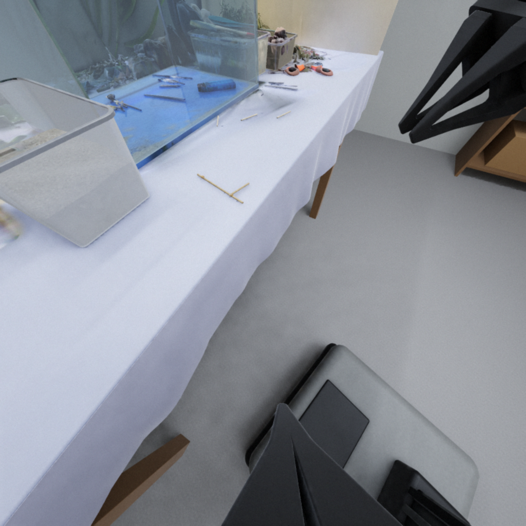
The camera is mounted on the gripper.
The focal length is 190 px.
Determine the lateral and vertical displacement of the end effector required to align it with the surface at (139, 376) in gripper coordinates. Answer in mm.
left: 125 millimetres and down: 33 millimetres
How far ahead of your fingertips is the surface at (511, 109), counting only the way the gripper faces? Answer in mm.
around 81 millimetres
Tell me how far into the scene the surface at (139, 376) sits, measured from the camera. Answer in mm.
around 180 millimetres
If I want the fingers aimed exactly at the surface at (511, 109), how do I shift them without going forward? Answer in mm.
right: 204 millimetres and up: 205 millimetres
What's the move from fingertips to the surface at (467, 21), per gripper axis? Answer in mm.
right: 156 millimetres, up: 269 millimetres and forward: 75 millimetres
